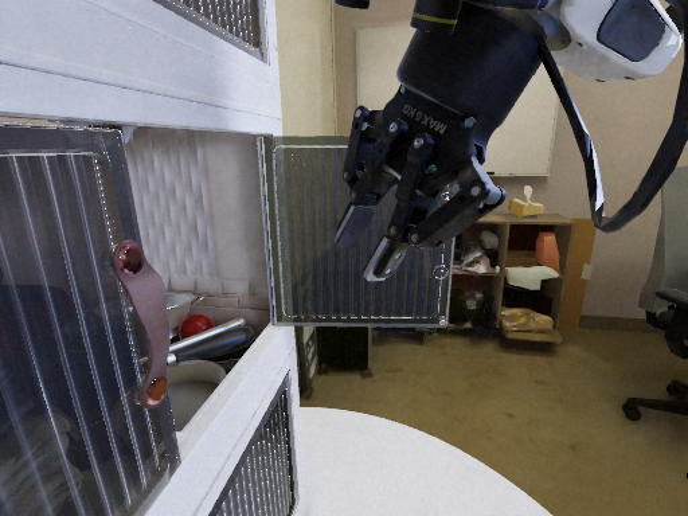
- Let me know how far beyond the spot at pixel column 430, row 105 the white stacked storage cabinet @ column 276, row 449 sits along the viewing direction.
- 18.8 cm
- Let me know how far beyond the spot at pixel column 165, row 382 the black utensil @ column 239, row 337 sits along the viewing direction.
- 20.1 cm
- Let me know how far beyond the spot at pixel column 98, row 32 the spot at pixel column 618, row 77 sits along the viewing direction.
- 4.6 cm
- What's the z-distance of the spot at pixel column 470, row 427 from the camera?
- 164.0 cm
